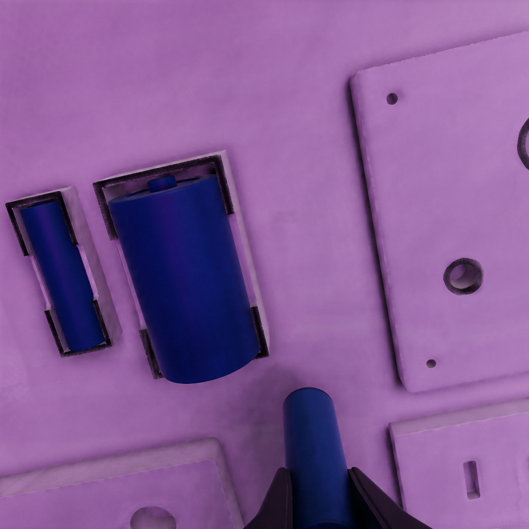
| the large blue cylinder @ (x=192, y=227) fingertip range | 3 in |
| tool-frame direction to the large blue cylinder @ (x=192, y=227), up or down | up |
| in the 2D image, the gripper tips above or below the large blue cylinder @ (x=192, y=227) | below |
